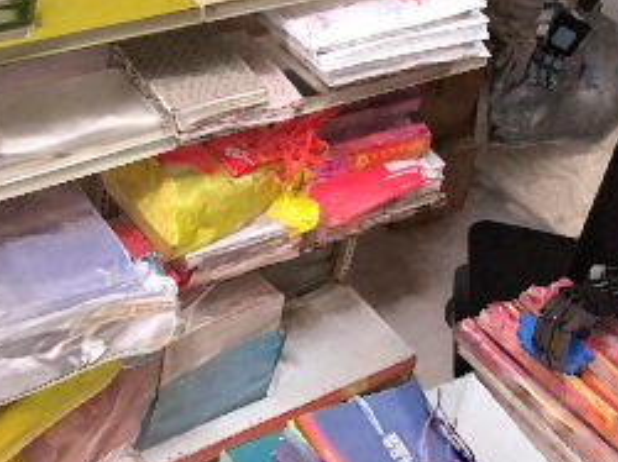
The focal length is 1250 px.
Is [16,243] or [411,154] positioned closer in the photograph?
[16,243]

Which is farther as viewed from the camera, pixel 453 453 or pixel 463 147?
pixel 463 147

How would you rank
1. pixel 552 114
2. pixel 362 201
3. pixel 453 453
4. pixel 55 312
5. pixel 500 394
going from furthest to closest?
pixel 552 114 > pixel 362 201 > pixel 500 394 > pixel 55 312 > pixel 453 453

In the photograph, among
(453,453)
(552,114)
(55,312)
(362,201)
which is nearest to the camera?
(453,453)

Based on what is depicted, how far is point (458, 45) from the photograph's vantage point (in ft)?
9.465

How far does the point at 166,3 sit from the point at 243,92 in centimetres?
28.9

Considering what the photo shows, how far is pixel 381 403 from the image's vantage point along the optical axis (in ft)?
7.787

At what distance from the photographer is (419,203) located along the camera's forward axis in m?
3.258

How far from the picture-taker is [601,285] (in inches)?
101.90

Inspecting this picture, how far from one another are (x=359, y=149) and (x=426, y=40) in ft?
1.355

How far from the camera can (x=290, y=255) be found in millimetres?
3041

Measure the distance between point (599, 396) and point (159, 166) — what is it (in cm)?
105.9

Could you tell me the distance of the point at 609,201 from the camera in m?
3.287

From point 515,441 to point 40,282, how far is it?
1028 millimetres

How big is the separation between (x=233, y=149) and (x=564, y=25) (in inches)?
47.01

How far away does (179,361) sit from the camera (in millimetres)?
3072

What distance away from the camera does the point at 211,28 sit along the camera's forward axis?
2.756 m

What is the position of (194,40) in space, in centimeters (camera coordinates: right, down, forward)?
(-25.2, -41.6, 269.9)

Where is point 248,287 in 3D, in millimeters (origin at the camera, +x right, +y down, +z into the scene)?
(-156, 145, 3224)

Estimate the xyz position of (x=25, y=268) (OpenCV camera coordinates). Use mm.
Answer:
(-568, 74, 2509)

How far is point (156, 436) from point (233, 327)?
1.124ft

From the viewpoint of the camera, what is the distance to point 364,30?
8.671 ft
